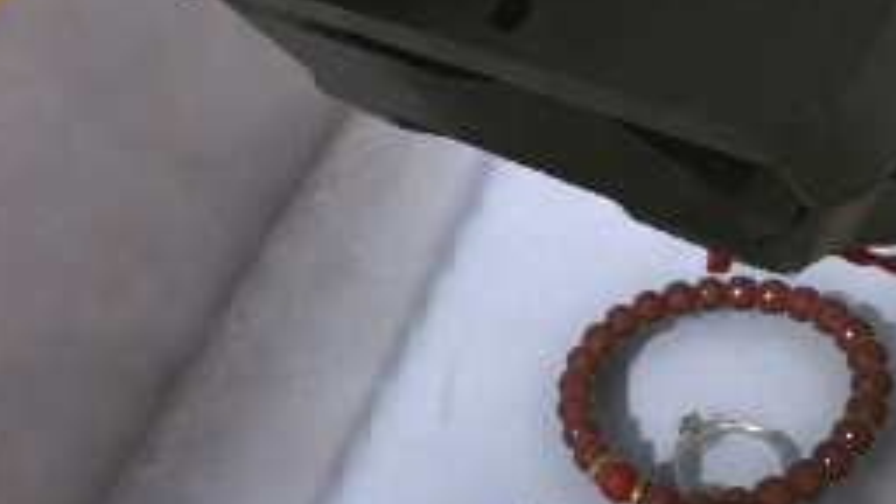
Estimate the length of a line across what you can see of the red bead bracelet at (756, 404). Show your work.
Real size ≈ 5.9 cm
Endpoints: (557, 404), (888, 404)
Size in the image = 888 - 557 = 331 px
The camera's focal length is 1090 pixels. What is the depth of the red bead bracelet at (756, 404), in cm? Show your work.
Distance from the camera = focal length × real size / size in the image = 1090 × 5.9 / 331 = 19.4 cm
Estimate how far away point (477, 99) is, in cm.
11.7
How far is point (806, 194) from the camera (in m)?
0.08
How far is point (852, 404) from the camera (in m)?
0.19
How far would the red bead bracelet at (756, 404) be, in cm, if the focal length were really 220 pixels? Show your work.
Distance from the camera = focal length × real size / size in the image = 220 × 5.9 / 331 = 3.9 cm
